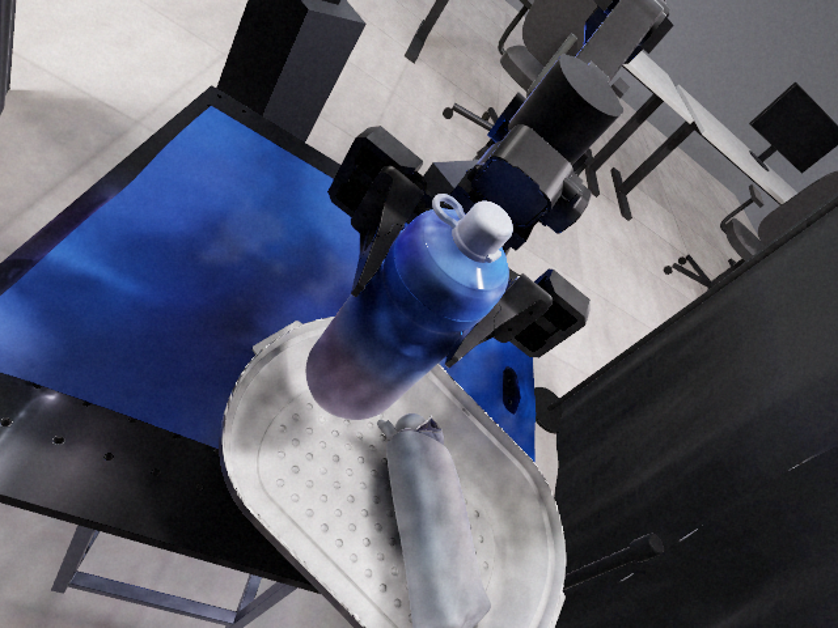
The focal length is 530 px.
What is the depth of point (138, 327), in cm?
41.4
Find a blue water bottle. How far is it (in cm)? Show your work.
Position in the image: (352, 380)
Opposite edges: (341, 306), (420, 379)
Apparent size = sqrt((420 - 341)**2 + (379 - 306)**2) = 108 px
Actual size ~ 7.0 cm
Distance = focal length * actual size / apparent size = 530 * 7.0 / 108 = 34.4 cm
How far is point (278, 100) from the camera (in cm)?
104.6
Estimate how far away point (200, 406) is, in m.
0.41
